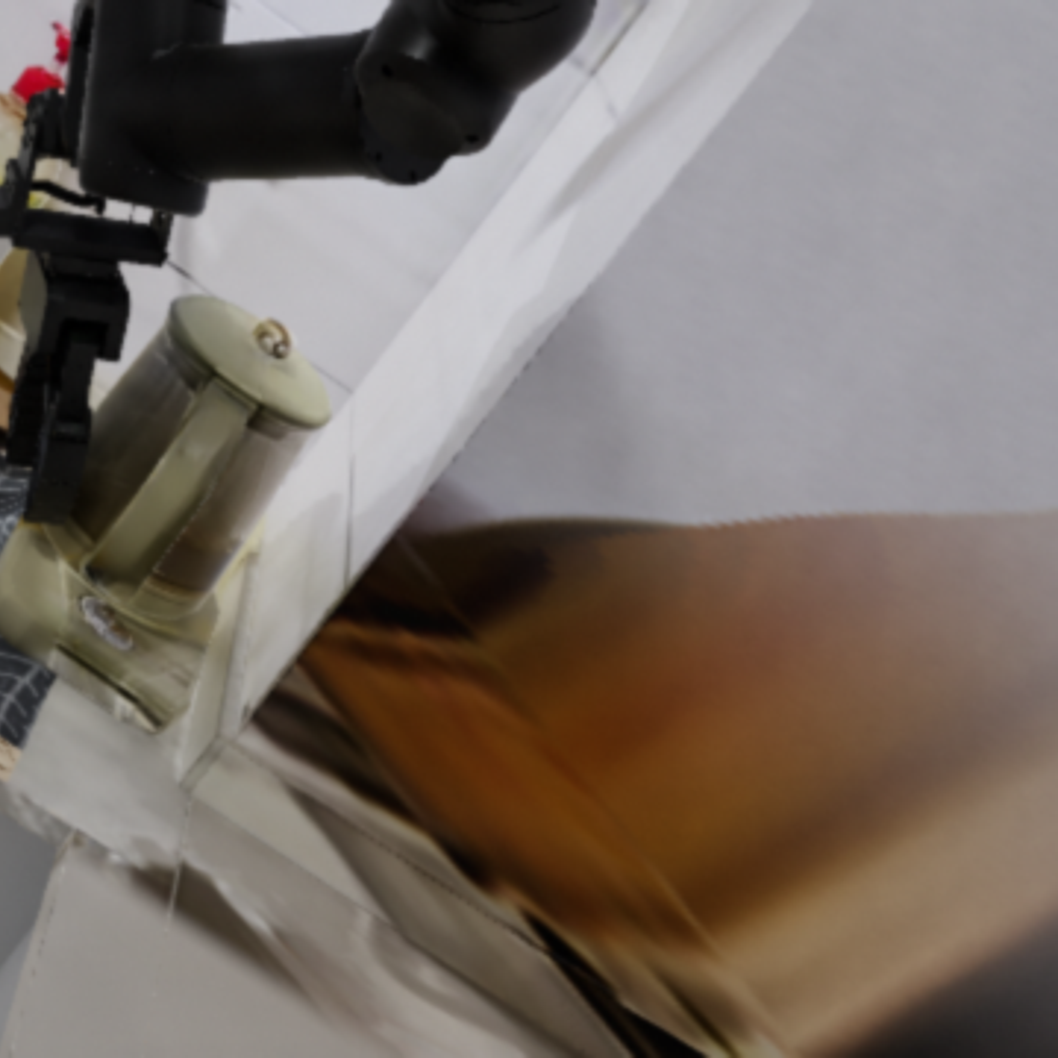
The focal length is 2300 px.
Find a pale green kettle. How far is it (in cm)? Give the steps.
Position in the image: (213, 368)
Opposite edges: (94, 587), (278, 320)
Size in pixels = sqrt((278 - 94)^2 + (587 - 320)^2) = 324 px
True size ≈ 21.2 cm
Distance from the camera = focal length * true size / size in pixels = 2300 * 21.2 / 324 = 150.5 cm
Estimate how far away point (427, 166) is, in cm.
119.5
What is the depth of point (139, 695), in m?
1.42
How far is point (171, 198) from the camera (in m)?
1.29
